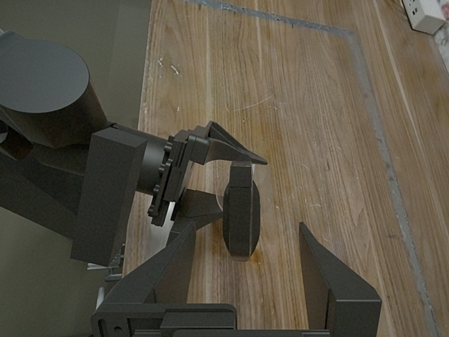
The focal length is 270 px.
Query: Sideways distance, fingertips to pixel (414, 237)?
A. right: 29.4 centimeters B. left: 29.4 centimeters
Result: A
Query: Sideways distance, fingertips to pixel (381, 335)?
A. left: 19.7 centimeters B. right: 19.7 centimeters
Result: B
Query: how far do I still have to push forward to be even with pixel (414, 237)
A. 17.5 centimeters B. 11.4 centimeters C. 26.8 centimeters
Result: C
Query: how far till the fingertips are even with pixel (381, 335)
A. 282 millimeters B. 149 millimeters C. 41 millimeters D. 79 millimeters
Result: B
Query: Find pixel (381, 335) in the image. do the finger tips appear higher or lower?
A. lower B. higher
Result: B
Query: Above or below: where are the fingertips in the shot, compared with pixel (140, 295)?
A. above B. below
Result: A
